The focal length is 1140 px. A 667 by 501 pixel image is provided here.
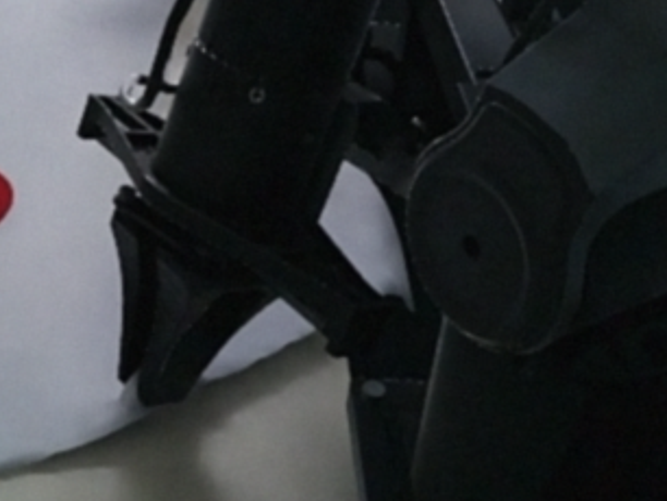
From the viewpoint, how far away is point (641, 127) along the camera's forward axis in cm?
28.0

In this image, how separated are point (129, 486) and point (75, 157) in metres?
0.229

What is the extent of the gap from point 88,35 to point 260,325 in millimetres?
307

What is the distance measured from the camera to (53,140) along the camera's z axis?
0.617 metres

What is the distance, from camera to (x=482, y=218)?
310 mm

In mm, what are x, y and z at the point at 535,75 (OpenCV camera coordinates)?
(50, -44, 291)

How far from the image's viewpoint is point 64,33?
721 mm

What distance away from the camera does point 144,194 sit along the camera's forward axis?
15.85 inches

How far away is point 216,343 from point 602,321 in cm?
16.5

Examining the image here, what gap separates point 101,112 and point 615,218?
229mm

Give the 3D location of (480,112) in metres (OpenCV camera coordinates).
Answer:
(0.038, -0.036, 0.300)

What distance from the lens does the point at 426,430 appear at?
387 millimetres

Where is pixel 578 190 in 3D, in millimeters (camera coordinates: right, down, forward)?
(59, -15, 282)

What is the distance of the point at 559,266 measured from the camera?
0.969 ft

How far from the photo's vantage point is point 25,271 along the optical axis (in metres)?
0.521

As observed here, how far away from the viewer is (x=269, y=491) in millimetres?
441
